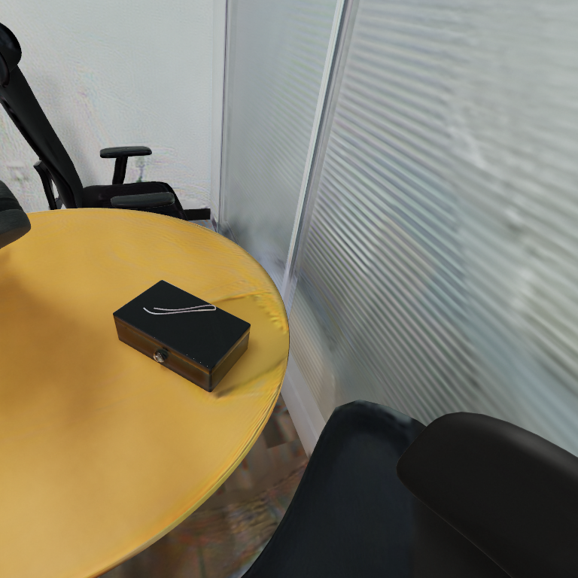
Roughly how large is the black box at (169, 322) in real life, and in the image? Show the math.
Actual span ≈ 25.7 cm
Opposite edges: (130, 300), (236, 362)
Span in the image = √((236 − 130)² + (362 − 300)²) = 123 px
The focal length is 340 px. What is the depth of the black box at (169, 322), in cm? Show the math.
Depth = focal length × actual span ÷ span in the image = 340 × 25.7 ÷ 123 = 71.0 cm
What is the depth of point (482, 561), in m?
0.407
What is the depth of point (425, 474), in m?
0.315
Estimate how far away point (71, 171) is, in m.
1.589
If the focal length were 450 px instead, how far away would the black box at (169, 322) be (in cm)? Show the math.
Depth = focal length × actual span ÷ span in the image = 450 × 25.7 ÷ 123 = 94.0 cm
